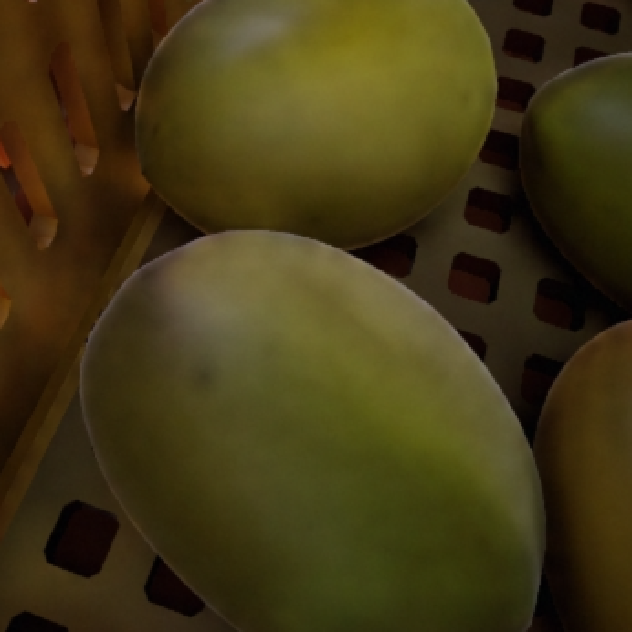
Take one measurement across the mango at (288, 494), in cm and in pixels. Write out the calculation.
Real size ≈ 5.2 cm
Opposite edges: (192, 591), (454, 329)
Size in the image = sqrt((454 - 192)^2 + (591 - 329)^2) = 371 px
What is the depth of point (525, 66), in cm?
19.1
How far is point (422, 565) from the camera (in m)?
0.088
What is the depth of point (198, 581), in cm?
9.4
